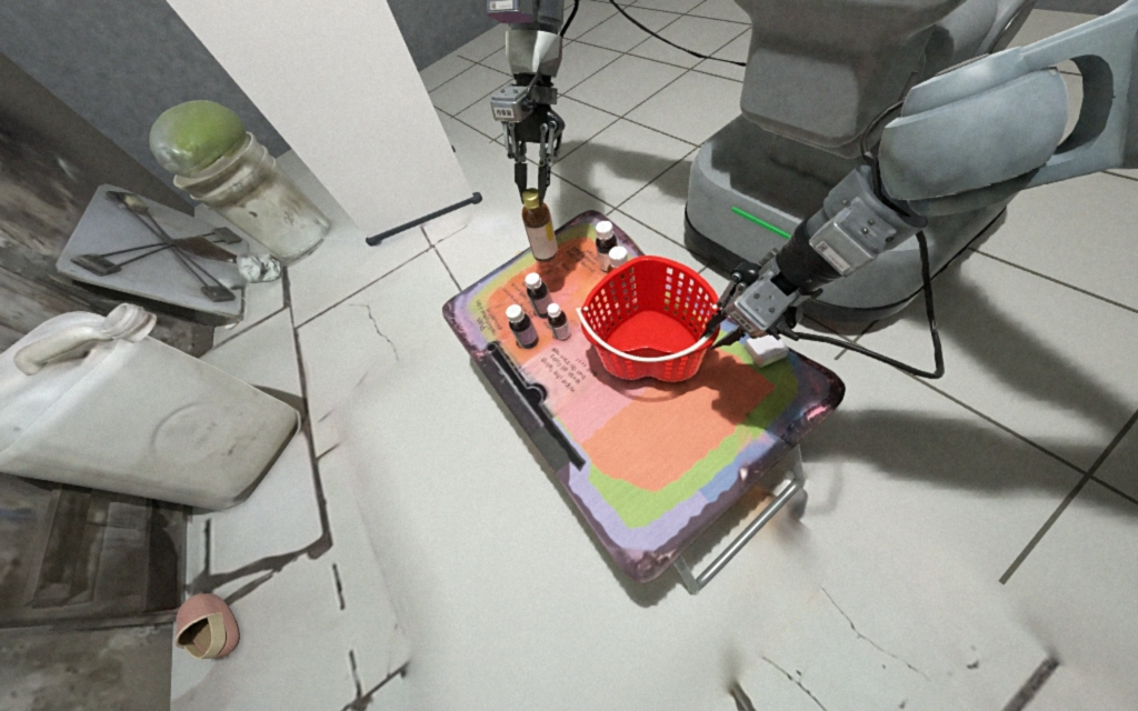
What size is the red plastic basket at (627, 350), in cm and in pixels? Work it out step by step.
Real size: about 22.2 cm
Opposite edges: (606, 368), (700, 275)
Size in pixels = sqrt((700 - 606)^2 + (368 - 275)^2) = 132 px
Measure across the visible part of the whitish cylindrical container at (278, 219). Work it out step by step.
Real size: about 28.1 cm
Opposite edges: (230, 223), (286, 173)
Size in pixels = sqrt((286 - 230)^2 + (223 - 173)^2) = 75 px
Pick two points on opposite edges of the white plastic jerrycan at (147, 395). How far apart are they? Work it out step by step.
Real size: about 35.3 cm
Opposite edges: (131, 494), (157, 340)
Size in pixels = sqrt((157 - 131)^2 + (494 - 340)^2) = 156 px
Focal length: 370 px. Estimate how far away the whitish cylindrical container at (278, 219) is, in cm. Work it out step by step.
Depth = focal length * real size / size in pixels = 370 * 28.1 / 75 = 138.6 cm
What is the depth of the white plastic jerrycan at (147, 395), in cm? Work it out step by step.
Depth = focal length * real size / size in pixels = 370 * 35.3 / 156 = 83.7 cm
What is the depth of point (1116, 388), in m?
0.707
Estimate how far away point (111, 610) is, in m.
0.772
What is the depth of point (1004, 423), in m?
0.720
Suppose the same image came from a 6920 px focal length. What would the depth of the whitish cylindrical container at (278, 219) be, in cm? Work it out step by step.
Depth = focal length * real size / size in pixels = 6920 * 28.1 / 75 = 2592.7 cm
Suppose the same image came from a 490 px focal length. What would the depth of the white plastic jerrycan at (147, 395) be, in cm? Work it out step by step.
Depth = focal length * real size / size in pixels = 490 * 35.3 / 156 = 110.9 cm
